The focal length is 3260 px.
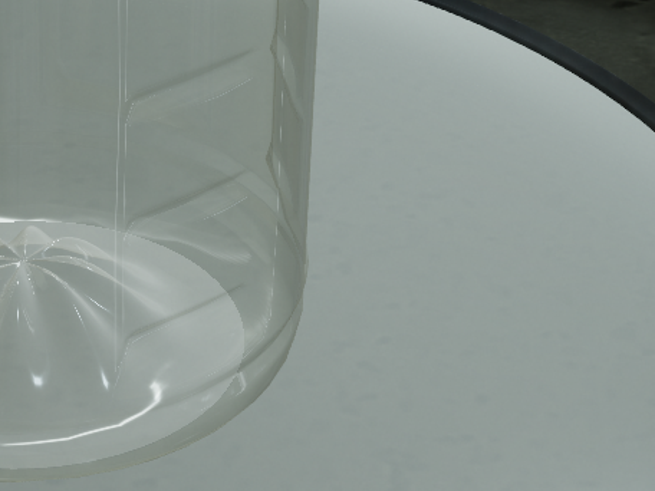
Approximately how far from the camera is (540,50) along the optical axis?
613mm

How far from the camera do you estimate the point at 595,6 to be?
0.662m

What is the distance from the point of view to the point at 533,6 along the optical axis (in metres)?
0.661

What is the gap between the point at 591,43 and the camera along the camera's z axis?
0.649m
